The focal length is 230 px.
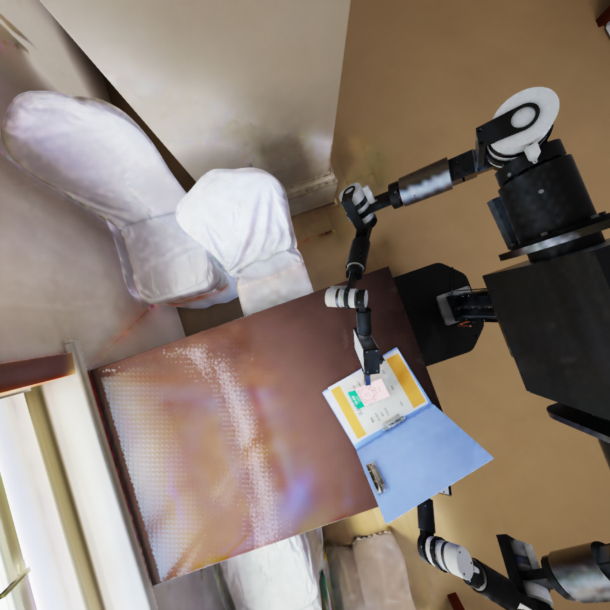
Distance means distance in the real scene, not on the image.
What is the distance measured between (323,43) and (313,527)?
1.593 meters

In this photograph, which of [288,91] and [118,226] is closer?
[288,91]

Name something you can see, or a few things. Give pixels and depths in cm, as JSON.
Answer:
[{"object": "white chair cover", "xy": [166, 257], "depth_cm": 116.4}]

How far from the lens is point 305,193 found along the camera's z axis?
1.402 meters

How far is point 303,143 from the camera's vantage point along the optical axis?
1066 mm

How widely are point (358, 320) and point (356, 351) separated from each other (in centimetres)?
14.4

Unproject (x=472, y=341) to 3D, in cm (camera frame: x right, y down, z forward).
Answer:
(92.1, 19.9, 127.5)

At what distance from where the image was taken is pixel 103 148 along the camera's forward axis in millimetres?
868

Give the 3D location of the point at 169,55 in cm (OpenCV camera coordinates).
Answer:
(-35.2, -64.8, 60.1)

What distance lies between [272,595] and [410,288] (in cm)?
168.1

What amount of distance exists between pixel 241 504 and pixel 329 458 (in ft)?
1.178

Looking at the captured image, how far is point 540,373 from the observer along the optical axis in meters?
0.560

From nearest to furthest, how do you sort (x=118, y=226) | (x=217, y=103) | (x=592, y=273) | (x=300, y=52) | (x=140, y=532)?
(x=592, y=273) < (x=300, y=52) < (x=217, y=103) < (x=140, y=532) < (x=118, y=226)

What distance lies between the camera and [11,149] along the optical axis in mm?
783

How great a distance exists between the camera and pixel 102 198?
3.444ft

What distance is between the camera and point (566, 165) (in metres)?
0.446

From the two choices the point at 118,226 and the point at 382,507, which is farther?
the point at 118,226

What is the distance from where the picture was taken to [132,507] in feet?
2.793
